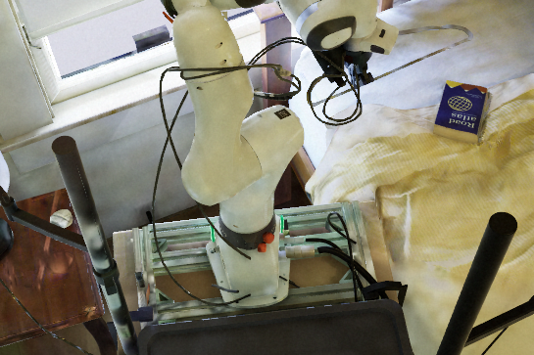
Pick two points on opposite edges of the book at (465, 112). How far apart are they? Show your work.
Physical span ≈ 10.6 cm
Opposite edges: (439, 107), (483, 116)
Span in pixels = √((483 − 439)² + (116 − 107)²) = 45 px
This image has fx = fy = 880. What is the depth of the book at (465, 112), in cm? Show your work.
Distance from the camera = focal length × physical span / span in pixels = 880 × 10.6 / 45 = 207.3 cm
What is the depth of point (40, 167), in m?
2.515
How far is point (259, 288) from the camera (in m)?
1.826
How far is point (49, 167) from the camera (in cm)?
253.0
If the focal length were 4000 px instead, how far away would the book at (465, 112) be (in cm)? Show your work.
Distance from the camera = focal length × physical span / span in pixels = 4000 × 10.6 / 45 = 942.2 cm
